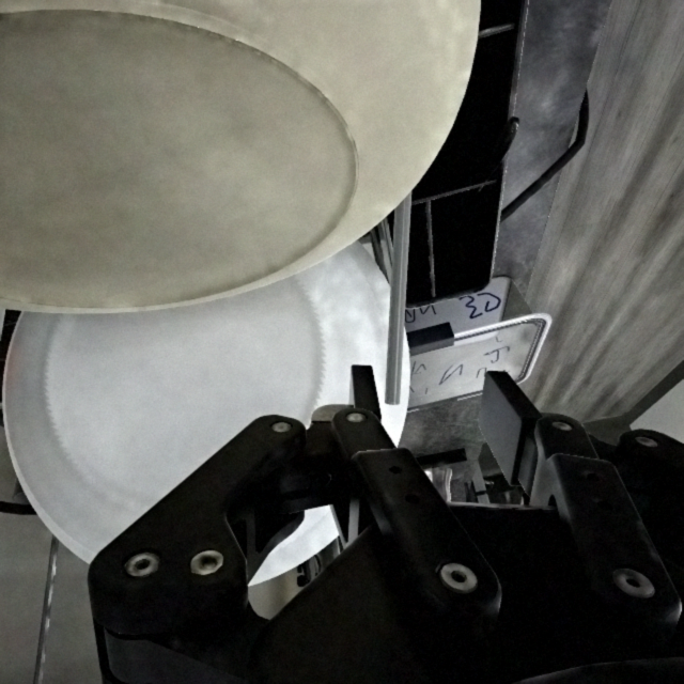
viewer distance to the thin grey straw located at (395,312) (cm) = 24.4
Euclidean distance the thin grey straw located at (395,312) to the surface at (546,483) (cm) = 14.6
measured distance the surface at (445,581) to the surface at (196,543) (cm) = 4.0
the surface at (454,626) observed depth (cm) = 6.6
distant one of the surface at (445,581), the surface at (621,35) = surface at (621,35)
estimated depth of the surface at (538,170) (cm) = 45.5
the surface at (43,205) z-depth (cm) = 13.1
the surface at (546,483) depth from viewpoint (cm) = 10.7
